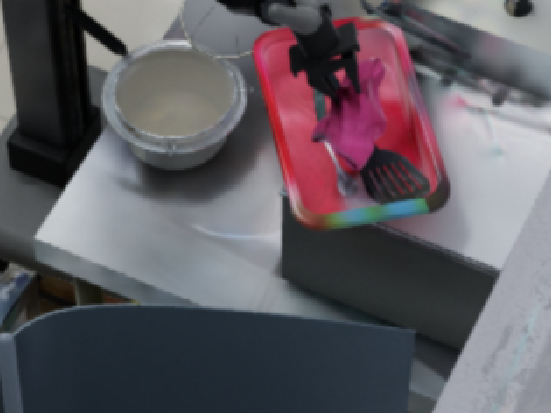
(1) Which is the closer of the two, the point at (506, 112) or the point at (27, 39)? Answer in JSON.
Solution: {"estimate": "point at (506, 112)"}
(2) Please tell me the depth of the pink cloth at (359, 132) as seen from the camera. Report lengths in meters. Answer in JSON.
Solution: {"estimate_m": 3.15}
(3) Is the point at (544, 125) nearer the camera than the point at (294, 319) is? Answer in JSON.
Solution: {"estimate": false}
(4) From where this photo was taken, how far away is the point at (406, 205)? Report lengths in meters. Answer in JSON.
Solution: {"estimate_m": 3.13}
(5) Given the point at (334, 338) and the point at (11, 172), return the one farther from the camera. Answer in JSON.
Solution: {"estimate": "point at (11, 172)"}
